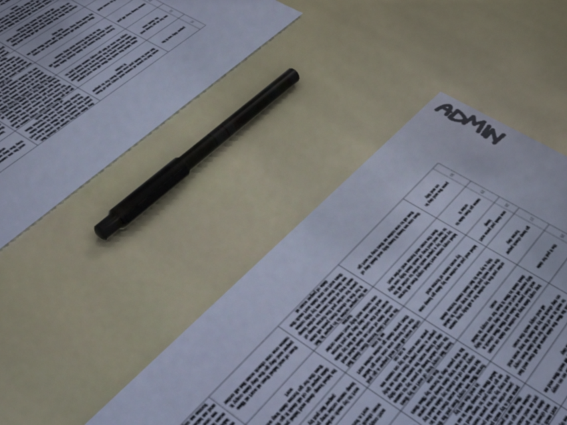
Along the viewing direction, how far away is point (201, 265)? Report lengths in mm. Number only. 388
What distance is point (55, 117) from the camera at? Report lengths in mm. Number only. 444
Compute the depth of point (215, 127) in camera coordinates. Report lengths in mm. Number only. 448
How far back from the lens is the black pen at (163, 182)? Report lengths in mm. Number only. 407
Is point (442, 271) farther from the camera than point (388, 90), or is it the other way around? point (388, 90)
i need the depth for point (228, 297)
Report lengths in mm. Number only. 376
